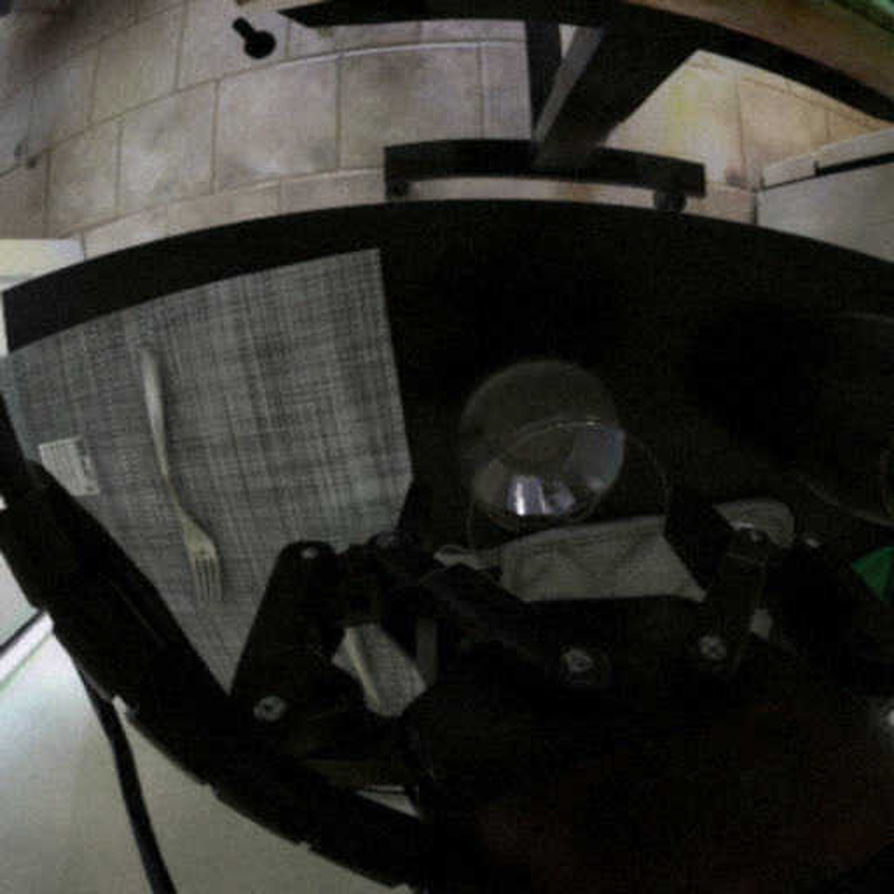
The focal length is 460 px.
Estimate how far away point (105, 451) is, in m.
0.26
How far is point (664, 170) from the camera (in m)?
0.70
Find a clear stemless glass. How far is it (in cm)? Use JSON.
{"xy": [554, 502], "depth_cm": 23.9}
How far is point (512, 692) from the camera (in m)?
0.07
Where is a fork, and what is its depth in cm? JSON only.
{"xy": [198, 547], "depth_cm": 27.9}
